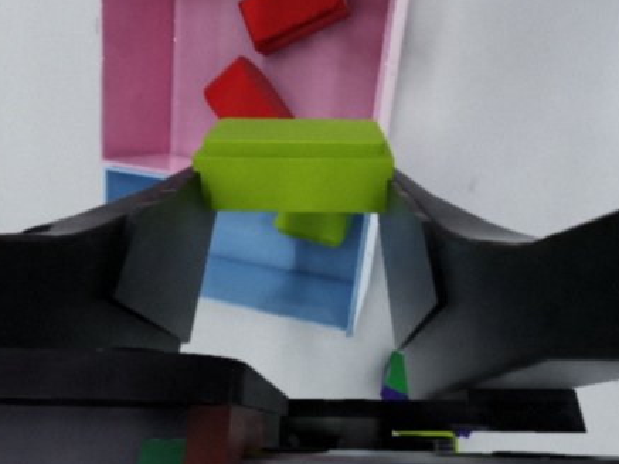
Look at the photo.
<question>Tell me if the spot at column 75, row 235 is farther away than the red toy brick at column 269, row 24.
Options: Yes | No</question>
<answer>No</answer>
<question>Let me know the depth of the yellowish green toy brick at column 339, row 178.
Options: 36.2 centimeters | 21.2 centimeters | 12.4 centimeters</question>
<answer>12.4 centimeters</answer>
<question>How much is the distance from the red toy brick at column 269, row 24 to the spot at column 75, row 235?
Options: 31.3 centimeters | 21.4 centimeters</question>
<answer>21.4 centimeters</answer>
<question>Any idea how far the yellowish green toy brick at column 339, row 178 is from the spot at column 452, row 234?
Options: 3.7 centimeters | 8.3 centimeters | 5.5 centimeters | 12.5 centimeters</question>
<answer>5.5 centimeters</answer>
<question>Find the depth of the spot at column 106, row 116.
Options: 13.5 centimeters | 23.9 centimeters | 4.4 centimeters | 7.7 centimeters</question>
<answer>23.9 centimeters</answer>
